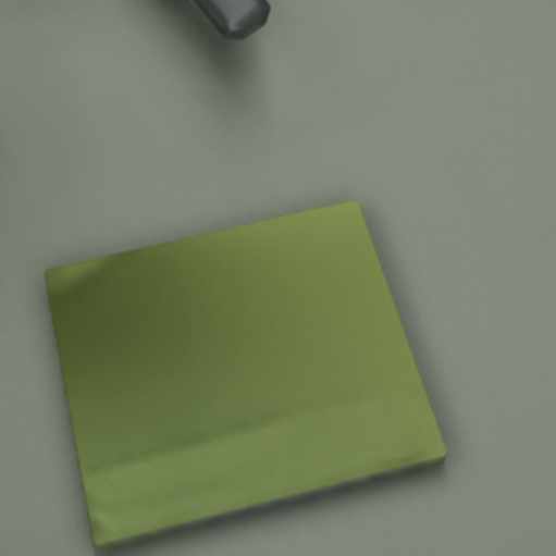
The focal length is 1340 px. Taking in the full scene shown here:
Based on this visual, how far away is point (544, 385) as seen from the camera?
466 mm

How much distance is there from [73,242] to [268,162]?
0.256 ft

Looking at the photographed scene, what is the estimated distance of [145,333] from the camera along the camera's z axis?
1.523ft

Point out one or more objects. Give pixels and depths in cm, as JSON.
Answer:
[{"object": "flat yellow-green block", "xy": [150, 371], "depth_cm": 45.9}]

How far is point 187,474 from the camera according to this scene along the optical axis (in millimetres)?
444

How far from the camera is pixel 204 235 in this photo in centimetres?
47.9

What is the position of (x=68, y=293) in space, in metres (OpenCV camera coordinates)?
(-0.074, 0.005, 0.470)

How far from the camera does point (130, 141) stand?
1.658 feet

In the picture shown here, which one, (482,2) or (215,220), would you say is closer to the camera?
(215,220)

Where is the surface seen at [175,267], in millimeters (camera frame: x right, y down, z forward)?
(-36, -4, 474)

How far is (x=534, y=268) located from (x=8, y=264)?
7.48 inches

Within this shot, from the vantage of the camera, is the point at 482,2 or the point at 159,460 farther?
the point at 482,2

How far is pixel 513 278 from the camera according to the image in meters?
0.483

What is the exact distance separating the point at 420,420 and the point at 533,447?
0.041m

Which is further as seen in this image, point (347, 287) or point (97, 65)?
point (97, 65)

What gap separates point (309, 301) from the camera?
1.538 ft

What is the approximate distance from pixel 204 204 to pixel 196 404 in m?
0.081

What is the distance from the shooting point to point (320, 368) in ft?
1.506
